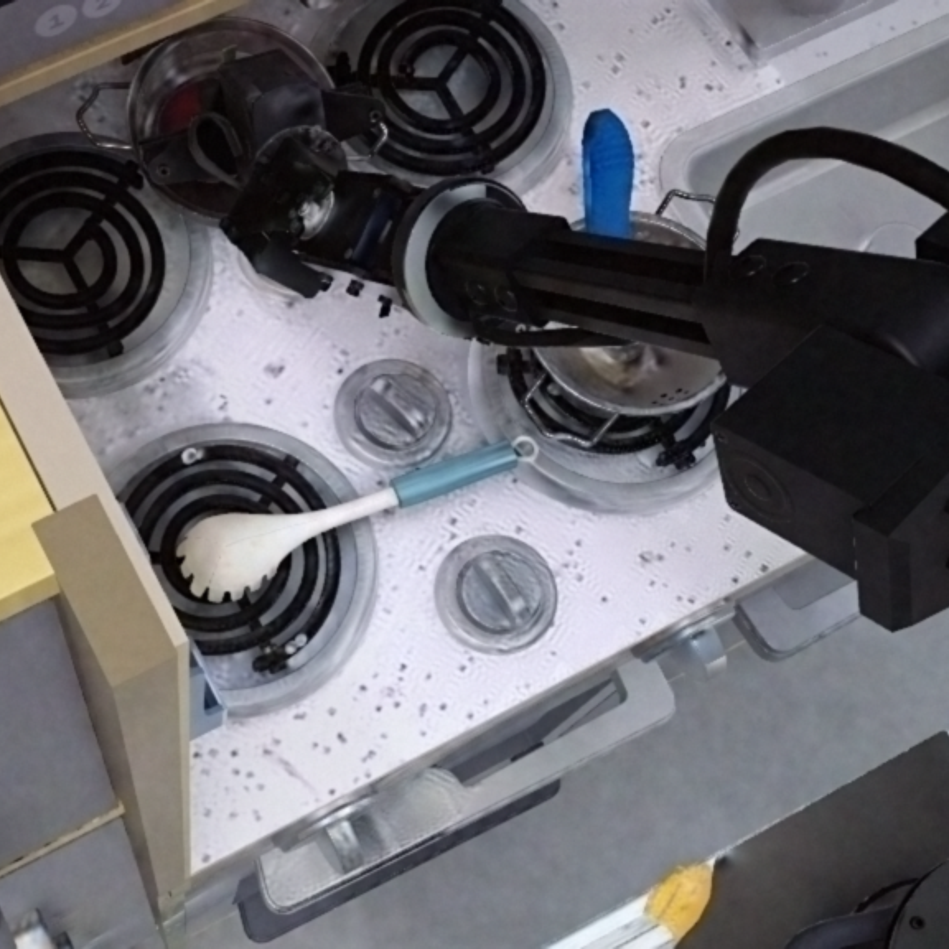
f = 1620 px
Q: How broad is the stove knob @ <381, 404>, in cm?
A: 3.6 centimetres
Q: Compute the norm of the vector from the panel knob @ <338, 837> to the silver colander @ <598, 378>. [cm]
A: 23.6 centimetres
